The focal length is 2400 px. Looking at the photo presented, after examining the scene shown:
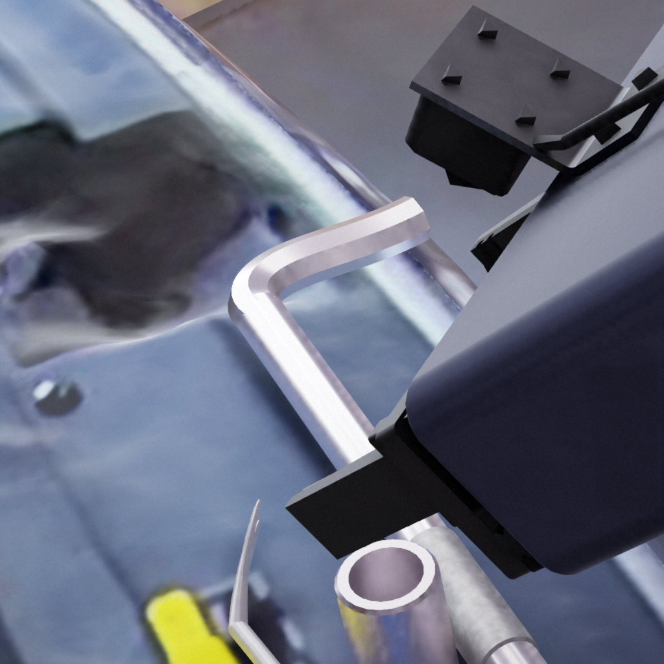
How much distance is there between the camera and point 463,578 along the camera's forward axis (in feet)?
1.930

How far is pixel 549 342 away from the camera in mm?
388

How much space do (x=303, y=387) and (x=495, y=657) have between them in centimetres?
11.9

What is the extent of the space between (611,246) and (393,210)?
1.081ft

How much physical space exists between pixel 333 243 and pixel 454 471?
29.7 cm

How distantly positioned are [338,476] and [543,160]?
0.079 m

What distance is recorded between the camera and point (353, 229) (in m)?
0.712

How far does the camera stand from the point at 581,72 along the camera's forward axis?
462mm

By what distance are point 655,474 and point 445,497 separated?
0.050 m

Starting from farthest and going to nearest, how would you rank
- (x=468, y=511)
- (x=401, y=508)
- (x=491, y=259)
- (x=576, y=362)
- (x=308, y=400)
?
1. (x=308, y=400)
2. (x=491, y=259)
3. (x=401, y=508)
4. (x=468, y=511)
5. (x=576, y=362)

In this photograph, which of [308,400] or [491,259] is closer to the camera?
[491,259]

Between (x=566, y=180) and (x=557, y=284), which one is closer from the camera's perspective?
(x=557, y=284)

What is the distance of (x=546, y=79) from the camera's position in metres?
0.459

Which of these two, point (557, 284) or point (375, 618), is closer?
point (557, 284)

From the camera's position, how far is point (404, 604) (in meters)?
0.552

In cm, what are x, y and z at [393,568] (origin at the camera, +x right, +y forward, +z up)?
(1.5, 57.1, -5.6)

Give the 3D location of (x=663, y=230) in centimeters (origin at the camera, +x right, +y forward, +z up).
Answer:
(5.1, 37.1, 1.6)

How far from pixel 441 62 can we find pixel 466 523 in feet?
0.290

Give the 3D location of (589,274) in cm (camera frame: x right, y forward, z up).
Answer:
(4.1, 38.4, 0.9)

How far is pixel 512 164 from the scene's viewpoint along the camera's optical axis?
17.86 inches

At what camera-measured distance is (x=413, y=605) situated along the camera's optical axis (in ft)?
1.812

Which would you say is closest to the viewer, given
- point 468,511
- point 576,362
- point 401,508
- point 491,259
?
point 576,362

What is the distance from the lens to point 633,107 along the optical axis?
1.391 feet
